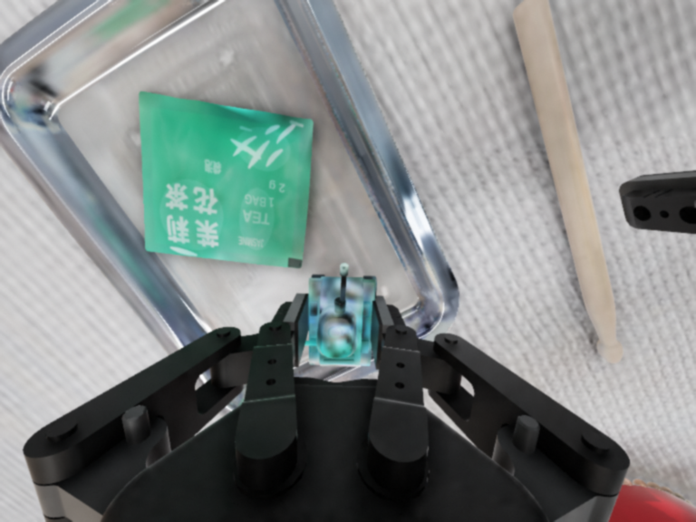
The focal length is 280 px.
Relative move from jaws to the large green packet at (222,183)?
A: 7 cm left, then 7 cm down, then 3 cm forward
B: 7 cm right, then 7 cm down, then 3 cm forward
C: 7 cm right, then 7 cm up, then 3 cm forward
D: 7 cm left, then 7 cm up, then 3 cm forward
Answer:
D
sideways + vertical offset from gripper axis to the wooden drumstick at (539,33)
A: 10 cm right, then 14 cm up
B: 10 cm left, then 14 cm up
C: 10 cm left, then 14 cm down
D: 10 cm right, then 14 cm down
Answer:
A
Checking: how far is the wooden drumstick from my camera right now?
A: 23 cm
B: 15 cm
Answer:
B
